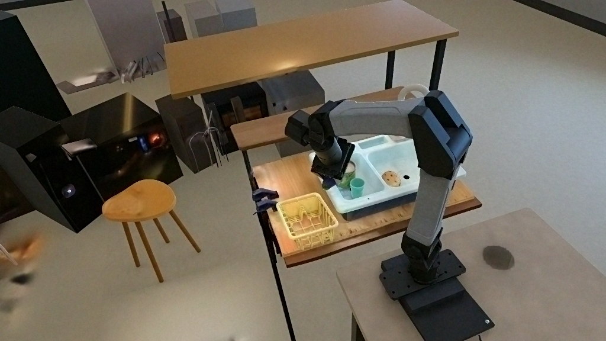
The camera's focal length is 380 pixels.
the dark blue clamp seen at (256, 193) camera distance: 1118 millimetres.
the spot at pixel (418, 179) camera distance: 1138 millimetres.
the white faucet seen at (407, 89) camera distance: 1090 millimetres.
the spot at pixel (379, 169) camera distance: 1182 millimetres.
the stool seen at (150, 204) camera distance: 1603 millimetres.
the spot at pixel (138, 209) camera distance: 1586 millimetres.
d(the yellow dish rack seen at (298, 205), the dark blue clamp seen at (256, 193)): 135 millimetres.
